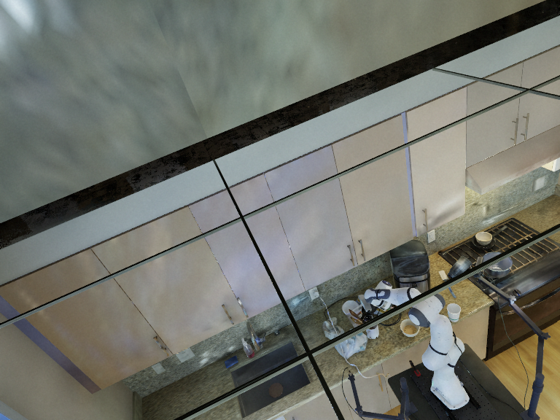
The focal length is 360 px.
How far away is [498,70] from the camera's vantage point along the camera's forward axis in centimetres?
204.0

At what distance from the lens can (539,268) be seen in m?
2.67

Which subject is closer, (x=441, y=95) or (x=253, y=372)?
(x=441, y=95)

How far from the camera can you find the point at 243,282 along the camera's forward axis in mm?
2152

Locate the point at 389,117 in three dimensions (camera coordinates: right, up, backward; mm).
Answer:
(594, 499, -1966)

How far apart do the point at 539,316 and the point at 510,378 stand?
561mm

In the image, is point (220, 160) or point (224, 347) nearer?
point (220, 160)

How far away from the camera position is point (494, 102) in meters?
2.13

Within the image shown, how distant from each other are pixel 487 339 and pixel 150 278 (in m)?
2.63

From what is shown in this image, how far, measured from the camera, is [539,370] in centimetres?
189.7

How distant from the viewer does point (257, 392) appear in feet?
9.00

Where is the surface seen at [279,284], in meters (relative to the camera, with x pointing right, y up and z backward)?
(-0.002, -0.459, -2.253)

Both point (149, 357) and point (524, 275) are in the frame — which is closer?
point (149, 357)

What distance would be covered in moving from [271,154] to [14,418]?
1560 millimetres

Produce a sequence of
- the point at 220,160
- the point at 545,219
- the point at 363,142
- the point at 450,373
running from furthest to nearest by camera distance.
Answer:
the point at 545,219 → the point at 450,373 → the point at 363,142 → the point at 220,160

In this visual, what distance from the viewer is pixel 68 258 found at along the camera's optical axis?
1.72 m

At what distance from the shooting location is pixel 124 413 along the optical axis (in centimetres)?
244.2

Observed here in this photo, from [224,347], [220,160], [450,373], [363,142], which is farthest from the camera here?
[224,347]

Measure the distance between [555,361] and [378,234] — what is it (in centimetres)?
204.8

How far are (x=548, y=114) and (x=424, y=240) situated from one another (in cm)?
119.6

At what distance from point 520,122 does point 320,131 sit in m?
1.38

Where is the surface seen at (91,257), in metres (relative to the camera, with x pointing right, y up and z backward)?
(-0.913, -0.228, -1.758)

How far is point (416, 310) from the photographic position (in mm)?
1910
